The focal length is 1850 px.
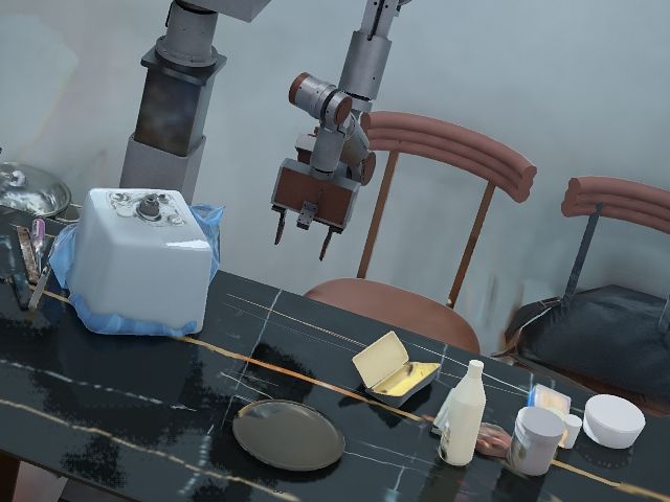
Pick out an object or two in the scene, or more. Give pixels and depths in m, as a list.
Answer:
- dark round dish [282, 427]: 3.322 m
- blue plastic bag [107, 325]: 3.490 m
- open glasses case [388, 362]: 3.619 m
- brown chair [404, 132]: 4.368 m

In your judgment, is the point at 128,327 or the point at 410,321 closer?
the point at 128,327

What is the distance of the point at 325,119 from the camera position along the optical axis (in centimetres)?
343.9

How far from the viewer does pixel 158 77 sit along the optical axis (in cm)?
395.7

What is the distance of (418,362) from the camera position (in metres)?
3.645

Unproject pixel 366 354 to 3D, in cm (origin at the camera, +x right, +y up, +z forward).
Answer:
(6.2, -19.9, 357.9)

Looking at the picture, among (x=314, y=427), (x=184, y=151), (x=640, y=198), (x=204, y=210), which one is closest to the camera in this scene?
(x=314, y=427)

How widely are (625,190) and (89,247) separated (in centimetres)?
140.0

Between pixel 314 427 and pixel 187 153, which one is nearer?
pixel 314 427

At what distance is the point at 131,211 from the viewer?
3507 mm

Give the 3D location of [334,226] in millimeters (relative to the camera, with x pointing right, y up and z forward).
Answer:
(-1, 47, 3509)

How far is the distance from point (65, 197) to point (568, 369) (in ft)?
4.397

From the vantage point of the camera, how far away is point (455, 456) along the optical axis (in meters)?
3.394

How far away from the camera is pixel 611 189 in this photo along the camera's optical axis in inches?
169.72

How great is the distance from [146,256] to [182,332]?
0.603 feet

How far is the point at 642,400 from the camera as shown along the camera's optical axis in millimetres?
4292

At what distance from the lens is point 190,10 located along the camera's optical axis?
12.987 feet

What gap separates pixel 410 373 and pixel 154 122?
0.840 m
